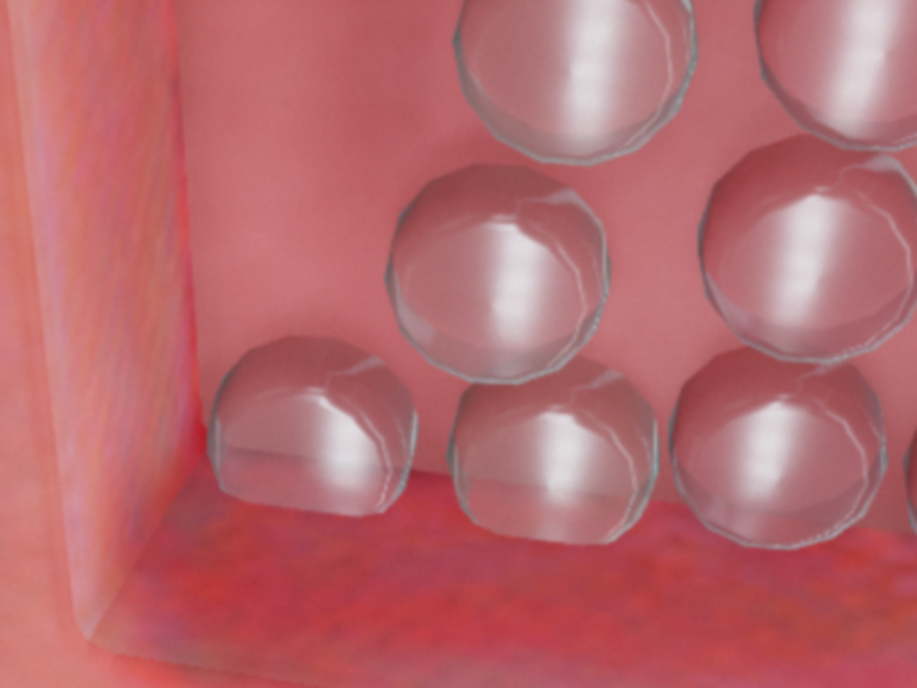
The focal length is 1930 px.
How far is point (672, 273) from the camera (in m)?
0.12
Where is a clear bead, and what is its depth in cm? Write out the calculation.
Location: (477, 312)
Edges: (384, 273), (610, 273)
Size in pixels = 610 − 384 = 226 px
Physical size ≈ 1.4 cm
Depth = focal length × physical size / size in pixels = 1930 × 1.4 / 226 = 12.0 cm
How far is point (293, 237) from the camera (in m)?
0.13
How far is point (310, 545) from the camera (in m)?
0.13
